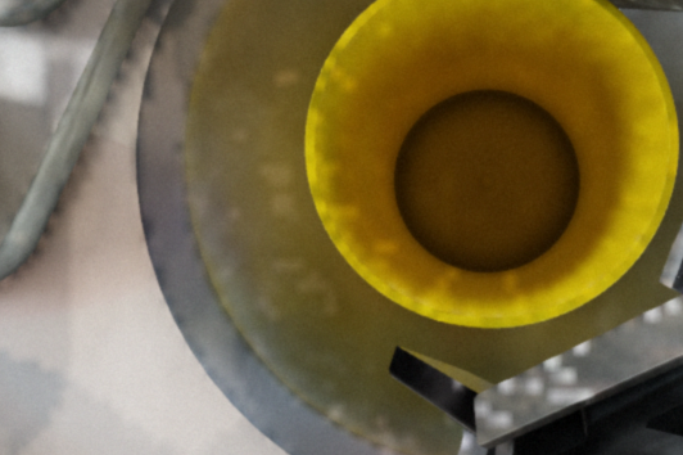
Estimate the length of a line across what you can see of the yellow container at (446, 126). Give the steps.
True size ≈ 7.7 cm
Opposite edges: (305, 144), (678, 144)
Apparent size = 678 - 305 = 373 px
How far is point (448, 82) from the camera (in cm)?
31.5
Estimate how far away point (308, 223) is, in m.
0.318
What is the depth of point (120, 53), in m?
0.276
